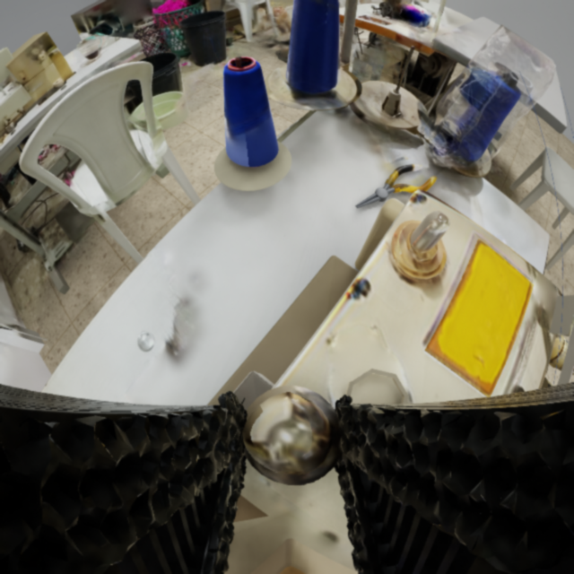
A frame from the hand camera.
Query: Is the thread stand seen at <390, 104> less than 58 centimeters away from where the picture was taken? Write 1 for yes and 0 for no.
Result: 1
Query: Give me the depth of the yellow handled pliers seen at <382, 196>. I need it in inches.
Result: approx. 14.6 inches
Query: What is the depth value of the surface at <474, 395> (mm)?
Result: approx. 87 millimeters
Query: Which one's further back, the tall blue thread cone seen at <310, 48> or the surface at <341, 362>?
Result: the tall blue thread cone seen at <310, 48>
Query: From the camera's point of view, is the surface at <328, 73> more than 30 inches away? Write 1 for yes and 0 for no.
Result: 0
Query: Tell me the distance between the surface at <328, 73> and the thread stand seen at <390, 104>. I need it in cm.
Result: approx. 15.0 centimeters
